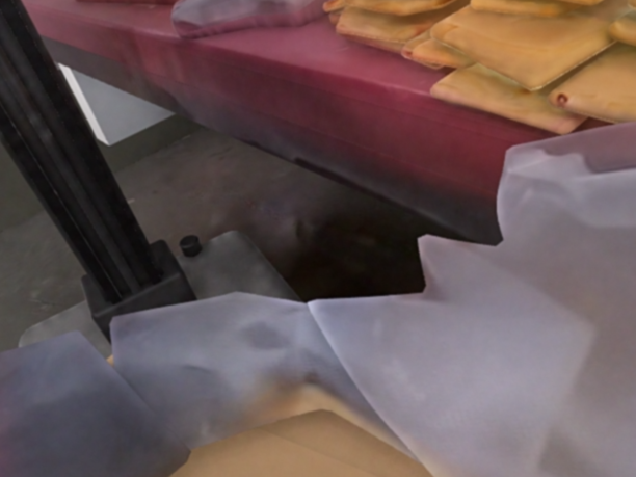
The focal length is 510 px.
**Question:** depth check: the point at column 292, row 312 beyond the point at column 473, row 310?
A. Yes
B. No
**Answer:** A. Yes

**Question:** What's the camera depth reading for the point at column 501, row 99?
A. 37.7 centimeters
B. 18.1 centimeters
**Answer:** A. 37.7 centimeters

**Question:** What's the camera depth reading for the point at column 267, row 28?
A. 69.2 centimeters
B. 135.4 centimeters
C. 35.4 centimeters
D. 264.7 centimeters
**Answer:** A. 69.2 centimeters

